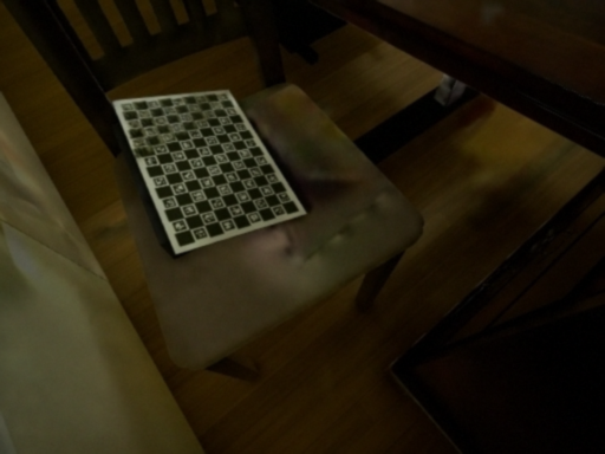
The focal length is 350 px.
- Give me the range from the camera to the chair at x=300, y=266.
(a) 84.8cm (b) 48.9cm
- b
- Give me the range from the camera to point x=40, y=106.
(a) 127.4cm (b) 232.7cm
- a
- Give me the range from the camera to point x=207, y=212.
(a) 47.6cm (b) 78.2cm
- a
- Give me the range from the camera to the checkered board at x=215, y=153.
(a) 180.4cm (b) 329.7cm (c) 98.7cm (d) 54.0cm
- d
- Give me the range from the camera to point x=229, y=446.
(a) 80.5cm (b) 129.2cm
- a
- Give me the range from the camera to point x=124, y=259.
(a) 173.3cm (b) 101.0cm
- b
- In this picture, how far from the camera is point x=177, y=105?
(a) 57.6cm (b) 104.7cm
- a
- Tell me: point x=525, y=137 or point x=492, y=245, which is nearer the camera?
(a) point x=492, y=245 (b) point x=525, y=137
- a
